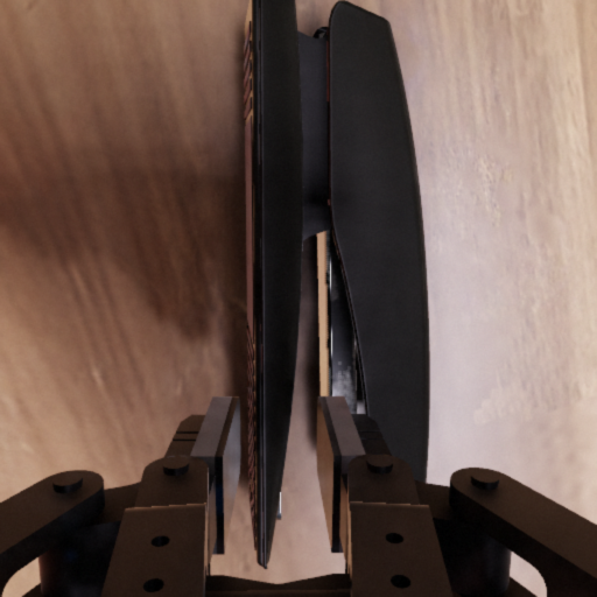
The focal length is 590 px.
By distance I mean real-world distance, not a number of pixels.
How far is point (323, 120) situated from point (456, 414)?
0.109 metres

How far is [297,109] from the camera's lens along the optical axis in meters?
0.145

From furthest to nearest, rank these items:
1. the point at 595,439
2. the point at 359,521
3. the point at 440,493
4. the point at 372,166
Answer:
the point at 595,439 > the point at 372,166 > the point at 440,493 > the point at 359,521

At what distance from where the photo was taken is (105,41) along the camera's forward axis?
17.3 cm

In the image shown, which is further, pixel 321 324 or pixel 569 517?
pixel 321 324

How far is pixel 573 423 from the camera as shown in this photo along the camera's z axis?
203mm

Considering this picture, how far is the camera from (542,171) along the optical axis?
0.610 ft

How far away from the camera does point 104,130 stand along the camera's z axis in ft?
0.583

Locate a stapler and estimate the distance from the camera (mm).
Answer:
(300,103), 146 mm

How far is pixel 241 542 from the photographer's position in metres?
0.206

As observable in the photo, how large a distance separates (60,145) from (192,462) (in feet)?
0.374

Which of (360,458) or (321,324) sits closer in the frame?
(360,458)

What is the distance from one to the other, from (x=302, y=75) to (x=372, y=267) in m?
0.053

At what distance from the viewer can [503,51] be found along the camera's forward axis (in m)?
0.178

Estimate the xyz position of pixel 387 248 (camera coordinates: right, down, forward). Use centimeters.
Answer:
(2.4, -1.3, 15.7)

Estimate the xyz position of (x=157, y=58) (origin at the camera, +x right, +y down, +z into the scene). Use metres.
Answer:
(-0.042, -0.071, 0.175)

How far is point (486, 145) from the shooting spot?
184mm

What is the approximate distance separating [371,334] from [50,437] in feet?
0.376
